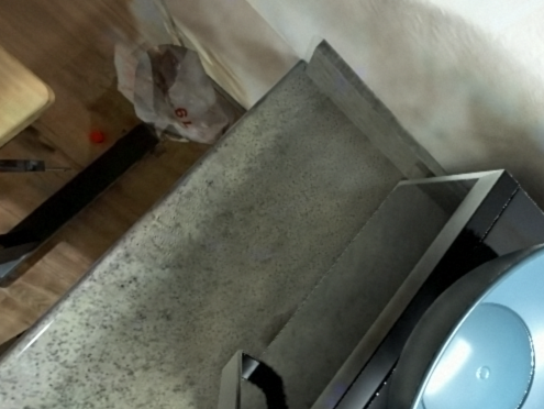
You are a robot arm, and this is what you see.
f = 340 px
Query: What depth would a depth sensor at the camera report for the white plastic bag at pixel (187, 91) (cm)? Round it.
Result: About 112 cm.
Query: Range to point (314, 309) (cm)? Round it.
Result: About 46 cm.
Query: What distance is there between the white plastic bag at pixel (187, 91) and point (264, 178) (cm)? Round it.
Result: About 65 cm.
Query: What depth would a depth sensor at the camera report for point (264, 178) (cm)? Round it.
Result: About 56 cm.
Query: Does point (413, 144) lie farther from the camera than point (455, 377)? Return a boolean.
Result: True
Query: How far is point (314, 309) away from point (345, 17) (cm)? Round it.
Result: About 36 cm.
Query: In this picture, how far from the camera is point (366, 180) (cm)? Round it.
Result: About 56 cm.
